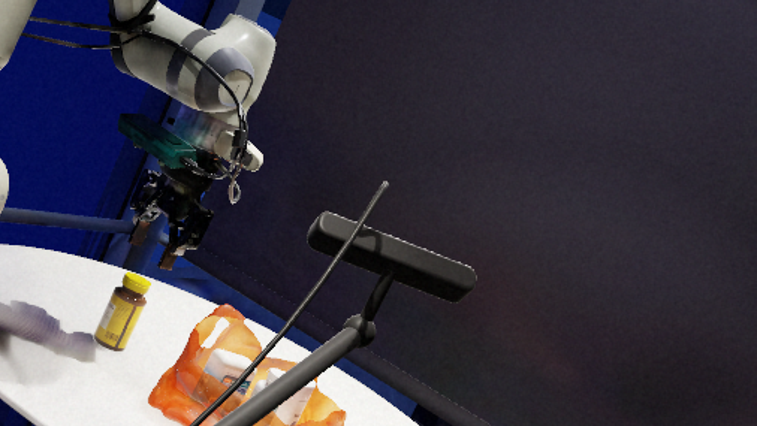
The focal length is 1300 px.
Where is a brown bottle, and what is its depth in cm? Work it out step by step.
Pixel: (108, 328)
Endpoints: (106, 348), (133, 290)
Apparent span = sqrt((133 - 106)^2 + (348 - 290)^2) = 64 px
Physical span ≈ 9.1 cm
Depth = focal length * physical span / apparent span = 1300 * 9.1 / 64 = 184.8 cm
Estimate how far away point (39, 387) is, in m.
1.585
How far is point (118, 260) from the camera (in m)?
3.258
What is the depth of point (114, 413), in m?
1.622
